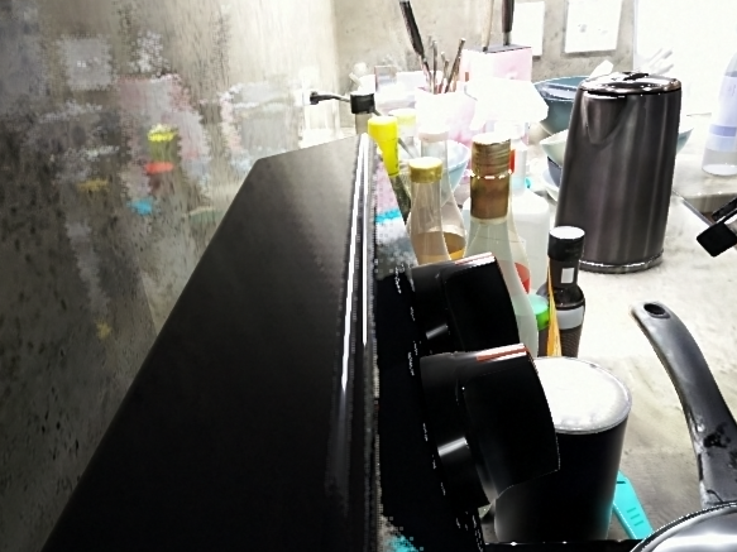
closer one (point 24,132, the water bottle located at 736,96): Point 24,132.
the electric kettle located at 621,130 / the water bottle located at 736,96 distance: 0.47 m.
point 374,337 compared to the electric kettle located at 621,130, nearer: Point 374,337.
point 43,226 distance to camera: 0.22 m.
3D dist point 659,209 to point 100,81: 0.78 m.
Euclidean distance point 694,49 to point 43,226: 1.69 m.
